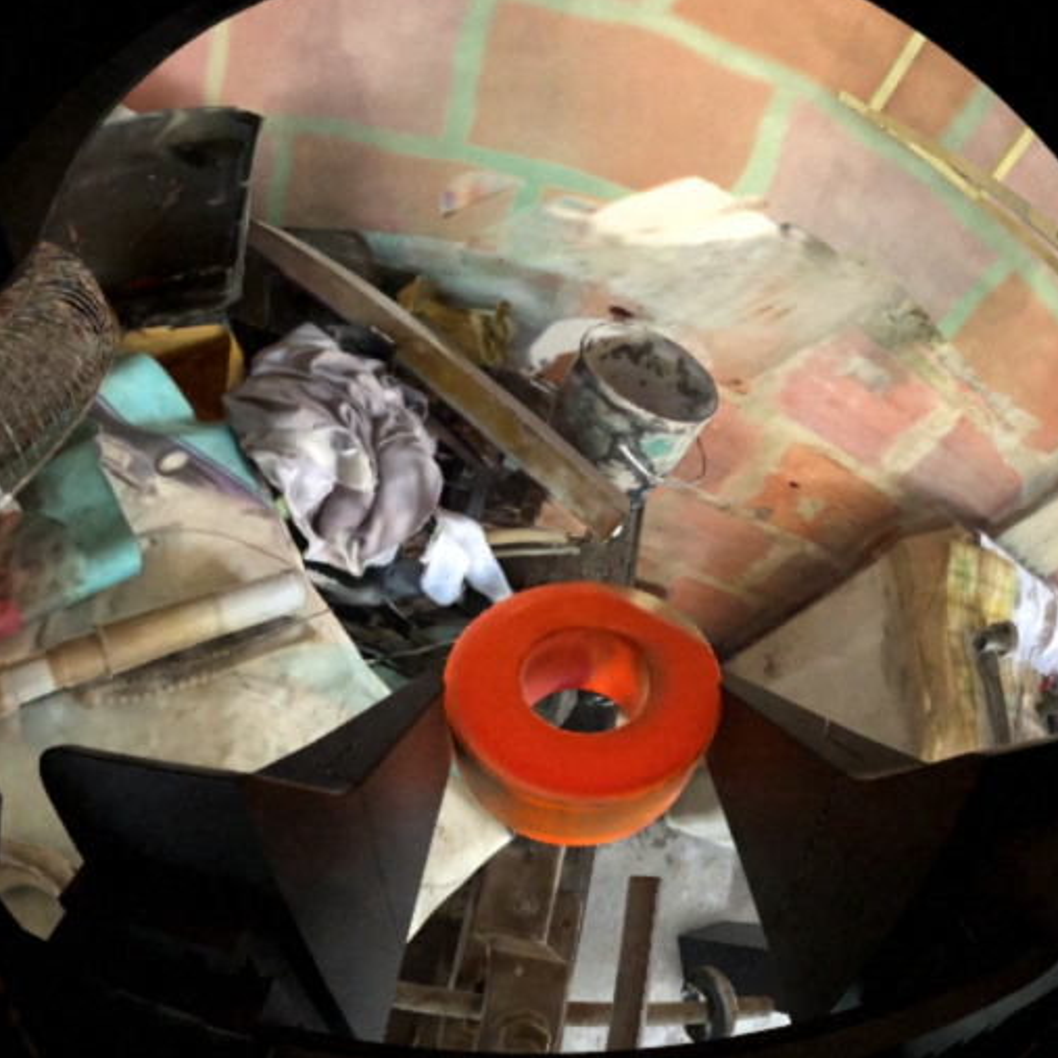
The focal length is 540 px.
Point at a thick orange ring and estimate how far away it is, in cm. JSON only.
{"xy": [497, 650], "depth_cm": 10.4}
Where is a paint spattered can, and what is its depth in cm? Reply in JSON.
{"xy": [610, 391], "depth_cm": 48.0}
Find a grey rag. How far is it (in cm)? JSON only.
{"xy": [339, 380], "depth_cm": 39.9}
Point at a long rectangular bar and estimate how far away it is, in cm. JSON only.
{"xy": [376, 307], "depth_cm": 46.3}
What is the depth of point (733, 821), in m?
0.089
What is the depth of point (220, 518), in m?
0.295
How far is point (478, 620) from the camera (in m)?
0.110
